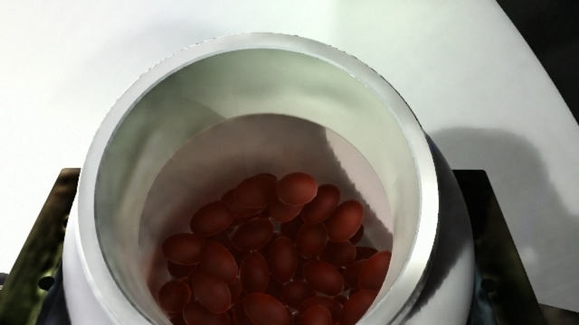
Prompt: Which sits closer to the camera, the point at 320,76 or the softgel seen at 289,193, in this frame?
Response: point at 320,76

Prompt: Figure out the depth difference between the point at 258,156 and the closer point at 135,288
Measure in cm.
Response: 6.4

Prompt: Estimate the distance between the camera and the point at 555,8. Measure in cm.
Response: 138.2

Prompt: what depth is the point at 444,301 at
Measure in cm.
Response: 7.3

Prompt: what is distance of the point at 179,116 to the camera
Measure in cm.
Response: 7.0

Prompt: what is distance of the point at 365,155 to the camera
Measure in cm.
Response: 7.5

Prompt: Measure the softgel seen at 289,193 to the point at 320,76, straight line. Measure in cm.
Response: 5.4

